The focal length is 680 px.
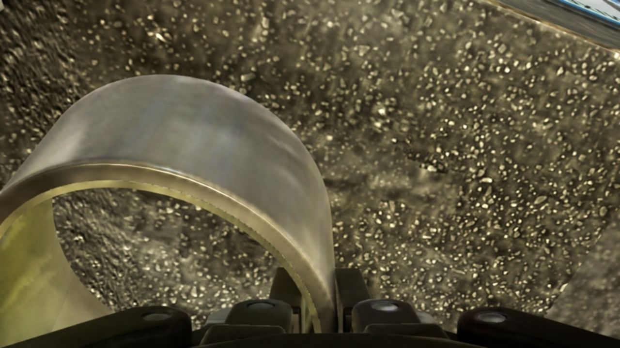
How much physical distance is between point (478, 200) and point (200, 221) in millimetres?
116

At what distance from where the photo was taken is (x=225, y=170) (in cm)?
13.9

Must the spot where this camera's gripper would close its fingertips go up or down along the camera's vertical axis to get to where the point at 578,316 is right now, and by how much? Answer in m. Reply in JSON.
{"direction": "down", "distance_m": 0.032}

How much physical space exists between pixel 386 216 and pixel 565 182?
0.074 meters

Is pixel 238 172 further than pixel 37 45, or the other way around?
pixel 37 45

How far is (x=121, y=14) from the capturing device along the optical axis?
24.4cm

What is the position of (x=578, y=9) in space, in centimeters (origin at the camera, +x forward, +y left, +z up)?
(44.2, -17.5, 10.7)

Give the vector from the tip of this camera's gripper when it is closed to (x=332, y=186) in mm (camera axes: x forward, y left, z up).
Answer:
(107, -7, 28)

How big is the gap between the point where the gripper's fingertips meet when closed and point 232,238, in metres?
0.124

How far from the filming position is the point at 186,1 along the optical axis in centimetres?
24.2

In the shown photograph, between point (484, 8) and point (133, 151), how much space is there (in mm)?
156

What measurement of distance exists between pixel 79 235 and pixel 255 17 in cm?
12.3

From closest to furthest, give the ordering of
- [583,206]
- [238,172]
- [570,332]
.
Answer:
[570,332] < [238,172] < [583,206]

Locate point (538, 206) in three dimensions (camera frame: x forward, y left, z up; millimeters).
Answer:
(281, -95, -13)

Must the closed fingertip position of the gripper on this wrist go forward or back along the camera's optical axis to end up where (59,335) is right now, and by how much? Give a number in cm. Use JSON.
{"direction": "back", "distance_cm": 6.1}

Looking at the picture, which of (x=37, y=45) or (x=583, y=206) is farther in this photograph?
(x=583, y=206)

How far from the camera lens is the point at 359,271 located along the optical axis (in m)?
0.163

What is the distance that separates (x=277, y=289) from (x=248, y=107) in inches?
1.90

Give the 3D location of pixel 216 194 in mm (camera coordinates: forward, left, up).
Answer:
(133, 18, -4)

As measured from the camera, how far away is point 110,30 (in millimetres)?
247

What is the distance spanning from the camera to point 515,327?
0.113 meters

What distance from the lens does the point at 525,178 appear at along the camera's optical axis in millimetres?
275

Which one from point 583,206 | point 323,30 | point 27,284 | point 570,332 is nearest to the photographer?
point 570,332

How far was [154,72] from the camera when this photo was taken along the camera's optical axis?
25.4 cm

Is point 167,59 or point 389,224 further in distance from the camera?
point 389,224

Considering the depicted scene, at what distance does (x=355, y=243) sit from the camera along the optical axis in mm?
290

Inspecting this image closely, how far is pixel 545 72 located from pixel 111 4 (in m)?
0.161
